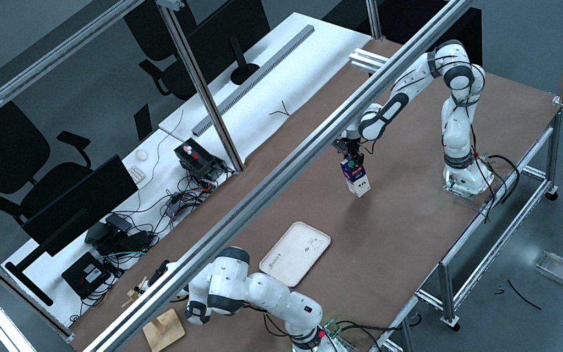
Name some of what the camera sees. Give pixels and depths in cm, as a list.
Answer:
- white tray [300,257]: 273.6 cm
- wooden cup rack [163,327]: 263.4 cm

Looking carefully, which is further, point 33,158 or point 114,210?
point 33,158

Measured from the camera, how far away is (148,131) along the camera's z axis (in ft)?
11.980

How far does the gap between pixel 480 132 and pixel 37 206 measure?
273.1cm

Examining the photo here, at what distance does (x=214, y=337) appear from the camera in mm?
2581

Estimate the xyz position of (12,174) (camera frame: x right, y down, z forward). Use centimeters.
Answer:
(-171.2, -0.9, 381.4)

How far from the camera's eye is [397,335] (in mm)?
3166

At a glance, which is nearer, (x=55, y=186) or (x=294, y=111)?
(x=294, y=111)

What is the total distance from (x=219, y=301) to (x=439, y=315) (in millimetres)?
1696

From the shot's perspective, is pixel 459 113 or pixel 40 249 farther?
pixel 40 249

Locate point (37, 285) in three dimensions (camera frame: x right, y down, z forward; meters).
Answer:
(-1.250, 0.559, 3.072)

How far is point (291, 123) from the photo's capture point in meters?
3.336

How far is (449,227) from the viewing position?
263.8 cm

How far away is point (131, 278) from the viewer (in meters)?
2.908

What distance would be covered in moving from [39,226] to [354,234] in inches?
57.29

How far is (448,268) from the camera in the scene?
269.6 centimetres

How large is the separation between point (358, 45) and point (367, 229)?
140.0cm

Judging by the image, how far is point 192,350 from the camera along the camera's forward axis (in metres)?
2.569
